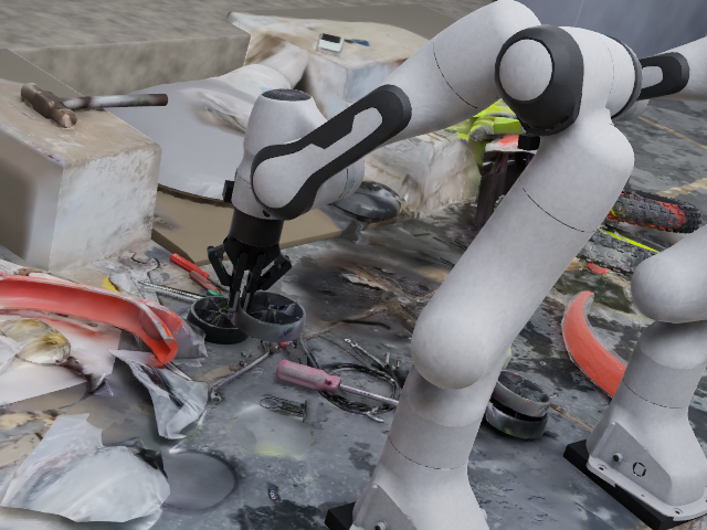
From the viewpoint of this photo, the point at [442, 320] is 1.4 meters away.
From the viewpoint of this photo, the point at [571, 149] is 1.3 meters away.
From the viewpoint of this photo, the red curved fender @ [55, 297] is 1.9 meters away.
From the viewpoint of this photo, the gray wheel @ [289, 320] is 1.8 meters away.
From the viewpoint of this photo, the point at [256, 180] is 1.5 meters away.
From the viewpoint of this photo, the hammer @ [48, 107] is 2.1 meters away.
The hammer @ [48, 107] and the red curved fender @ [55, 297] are 0.4 meters apart.
